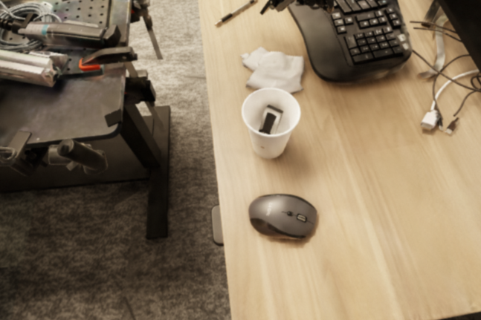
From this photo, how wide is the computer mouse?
Roughly 66 mm
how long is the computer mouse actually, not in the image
Roughly 105 mm
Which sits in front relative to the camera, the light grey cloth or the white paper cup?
The white paper cup
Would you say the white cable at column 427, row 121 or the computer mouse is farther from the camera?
The white cable
